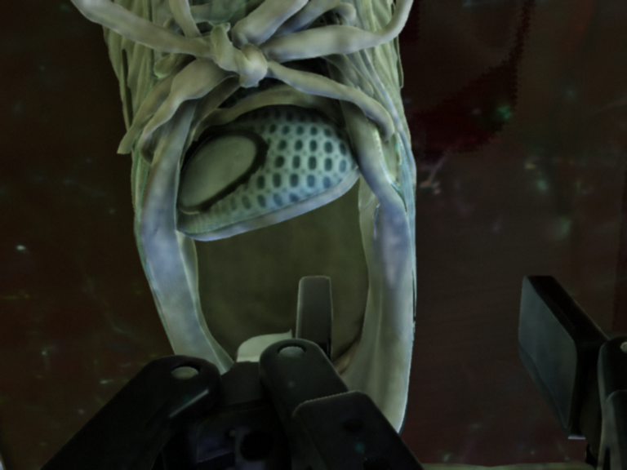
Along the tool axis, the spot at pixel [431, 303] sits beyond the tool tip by 11 cm.
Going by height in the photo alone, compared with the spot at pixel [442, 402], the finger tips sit higher.
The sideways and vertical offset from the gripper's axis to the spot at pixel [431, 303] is 2 cm to the right and 4 cm down.
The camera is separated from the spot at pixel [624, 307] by 29 cm.
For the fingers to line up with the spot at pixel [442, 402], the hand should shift 3 cm to the right.
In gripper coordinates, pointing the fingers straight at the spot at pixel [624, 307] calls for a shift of 10 cm to the right and 5 cm down.
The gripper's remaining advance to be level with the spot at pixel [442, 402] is 11 cm.
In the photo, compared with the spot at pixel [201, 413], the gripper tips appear higher.
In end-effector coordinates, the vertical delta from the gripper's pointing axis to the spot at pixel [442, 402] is 9 cm down.
